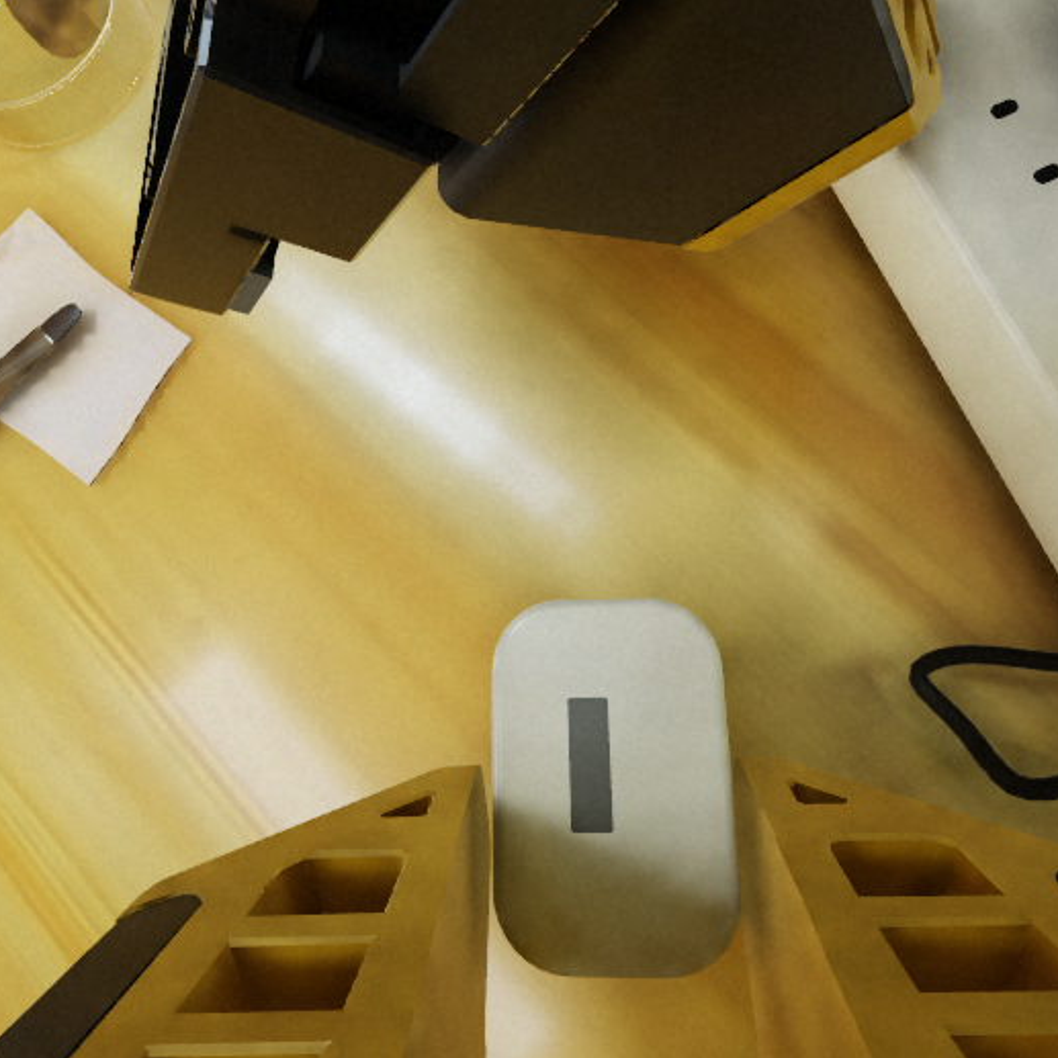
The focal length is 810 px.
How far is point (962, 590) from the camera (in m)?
0.141
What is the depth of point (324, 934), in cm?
5.9
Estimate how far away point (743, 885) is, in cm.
8.9
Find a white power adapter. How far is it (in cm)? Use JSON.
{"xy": [582, 709], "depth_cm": 8.5}
